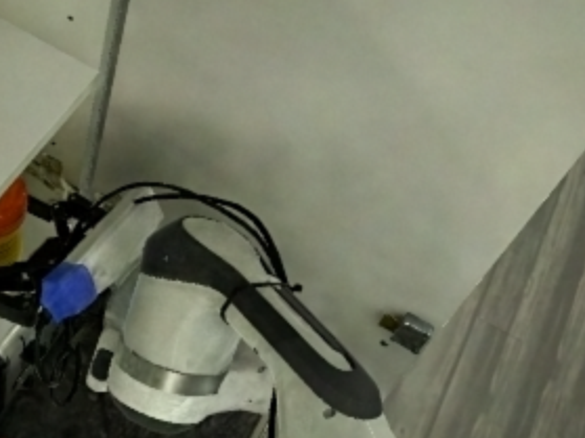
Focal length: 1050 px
Prompt: which is nearer, the spot at pixel x=378, y=149 or the spot at pixel x=53, y=166
Response: The spot at pixel x=378, y=149.

Prompt: Depth estimate for the spot at pixel x=424, y=139, please.
Response: 88.4 centimetres from the camera.

Prompt: The spot at pixel x=265, y=40 and the spot at pixel x=179, y=143: which of them is farther from the lens?
Response: The farther one is the spot at pixel x=179, y=143.

Prompt: Guess how far the spot at pixel x=26, y=34 is from the lens.
Response: Roughly 100.8 centimetres from the viewpoint.

